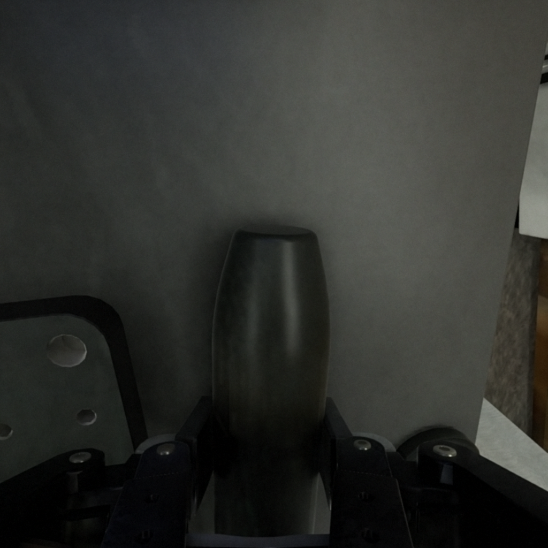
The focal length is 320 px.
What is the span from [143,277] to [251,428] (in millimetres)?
63

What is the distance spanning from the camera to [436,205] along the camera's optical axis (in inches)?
5.00

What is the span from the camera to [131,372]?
4.75 inches

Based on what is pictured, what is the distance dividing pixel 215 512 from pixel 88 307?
0.280 feet

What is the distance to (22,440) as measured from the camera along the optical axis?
0.345 ft

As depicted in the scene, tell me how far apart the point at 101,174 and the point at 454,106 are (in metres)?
0.125

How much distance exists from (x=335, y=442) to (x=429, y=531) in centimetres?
2.8

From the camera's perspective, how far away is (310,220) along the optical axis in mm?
119

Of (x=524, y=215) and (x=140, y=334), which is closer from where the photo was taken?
(x=140, y=334)

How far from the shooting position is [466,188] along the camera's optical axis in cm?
12.7

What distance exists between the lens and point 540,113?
0.985 m

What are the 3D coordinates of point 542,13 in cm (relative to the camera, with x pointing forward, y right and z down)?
(11.3, 9.5, -9.2)

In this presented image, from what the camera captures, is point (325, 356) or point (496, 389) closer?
point (325, 356)

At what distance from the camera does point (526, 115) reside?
0.123 metres

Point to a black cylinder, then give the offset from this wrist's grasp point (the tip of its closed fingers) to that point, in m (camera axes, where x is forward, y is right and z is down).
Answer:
[287, 387], offset (-0.041, 0.006, -0.028)

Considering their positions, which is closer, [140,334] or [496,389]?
[140,334]

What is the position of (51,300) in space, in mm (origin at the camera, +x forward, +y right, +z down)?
(107, -74, 9)

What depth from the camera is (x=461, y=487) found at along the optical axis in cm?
7.0
